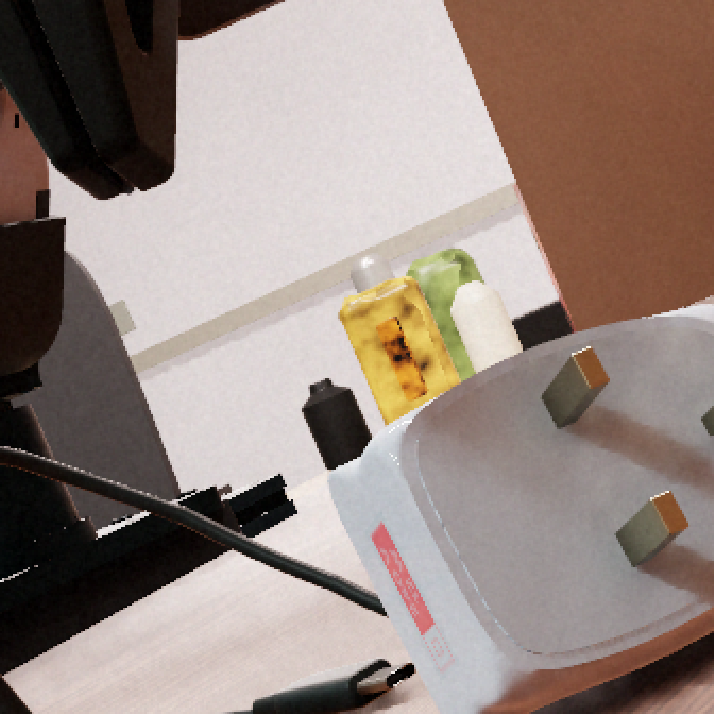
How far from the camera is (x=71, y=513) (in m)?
0.754

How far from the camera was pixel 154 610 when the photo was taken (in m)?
0.703

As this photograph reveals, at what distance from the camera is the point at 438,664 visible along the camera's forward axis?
279 mm

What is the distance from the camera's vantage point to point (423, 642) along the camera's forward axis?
281 mm

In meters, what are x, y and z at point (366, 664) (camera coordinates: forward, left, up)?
(0.350, -0.002, -0.056)

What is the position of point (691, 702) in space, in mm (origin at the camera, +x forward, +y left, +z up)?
(256, -45, -46)

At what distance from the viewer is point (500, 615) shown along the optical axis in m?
0.262

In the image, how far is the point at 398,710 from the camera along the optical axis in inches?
13.14

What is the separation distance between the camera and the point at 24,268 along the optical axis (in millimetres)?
742

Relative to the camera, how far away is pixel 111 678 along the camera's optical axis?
0.555 m
